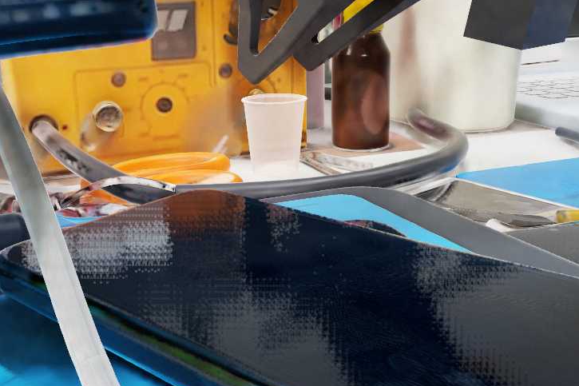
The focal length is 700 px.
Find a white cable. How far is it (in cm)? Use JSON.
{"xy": [0, 110], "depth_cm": 8.8}
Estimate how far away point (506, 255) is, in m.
0.207
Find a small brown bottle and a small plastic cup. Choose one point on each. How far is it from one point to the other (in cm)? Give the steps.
Small brown bottle: at (359, 93), depth ≈ 42.3 cm
Small plastic cup: at (283, 116), depth ≈ 36.8 cm
Difference in the image plane ≈ 5.5 cm
Depth difference = 42.3 - 36.8 = 5.5 cm
Distance = √(difference in the image plane² + depth difference²) = √(5.5² + 5.5²) = 7.8 cm
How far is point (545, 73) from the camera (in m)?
0.640
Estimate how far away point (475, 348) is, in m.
0.114
